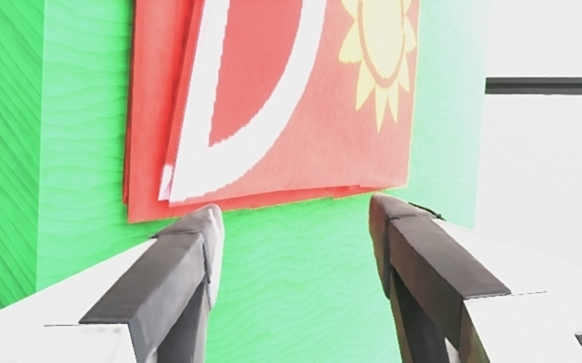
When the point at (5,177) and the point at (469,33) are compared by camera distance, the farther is the point at (469,33).
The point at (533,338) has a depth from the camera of 8.3 cm.
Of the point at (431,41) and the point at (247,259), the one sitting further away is the point at (431,41).
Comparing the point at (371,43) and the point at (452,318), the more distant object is the point at (371,43).
